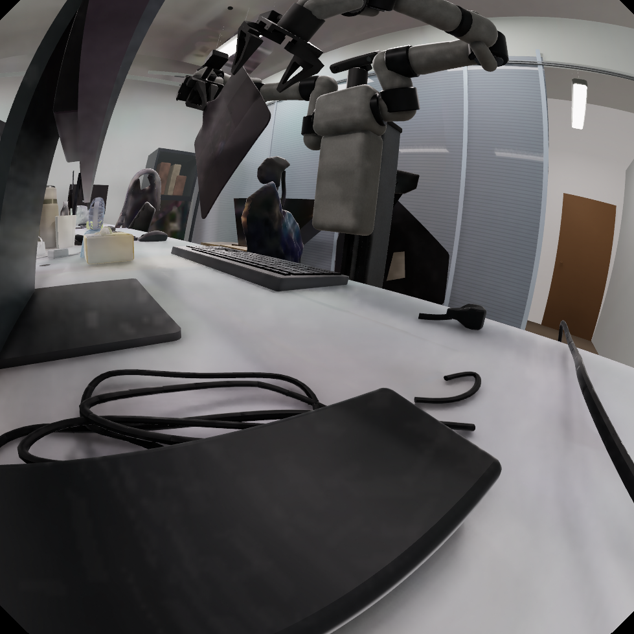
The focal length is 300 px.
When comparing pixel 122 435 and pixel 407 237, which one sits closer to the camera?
pixel 122 435

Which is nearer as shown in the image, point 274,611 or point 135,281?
point 274,611

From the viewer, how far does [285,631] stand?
0.026m

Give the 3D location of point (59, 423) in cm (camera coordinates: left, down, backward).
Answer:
(8.5, 3.5, -6.8)

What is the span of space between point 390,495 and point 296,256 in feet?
4.993

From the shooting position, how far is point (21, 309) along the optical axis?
171 millimetres

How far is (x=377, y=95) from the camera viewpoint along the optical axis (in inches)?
23.38

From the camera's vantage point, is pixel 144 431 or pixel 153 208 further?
pixel 153 208

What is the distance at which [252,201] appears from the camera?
1238mm

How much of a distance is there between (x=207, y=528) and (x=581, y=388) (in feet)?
0.495

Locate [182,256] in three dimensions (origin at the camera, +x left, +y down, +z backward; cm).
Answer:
(28.5, -12.8, -58.2)

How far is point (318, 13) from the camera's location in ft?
0.848

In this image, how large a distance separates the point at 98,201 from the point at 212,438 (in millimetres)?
686

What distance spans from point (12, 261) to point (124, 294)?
0.130 meters

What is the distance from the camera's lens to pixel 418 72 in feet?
1.670

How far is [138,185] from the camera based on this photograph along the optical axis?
178.8cm

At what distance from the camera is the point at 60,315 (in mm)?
185
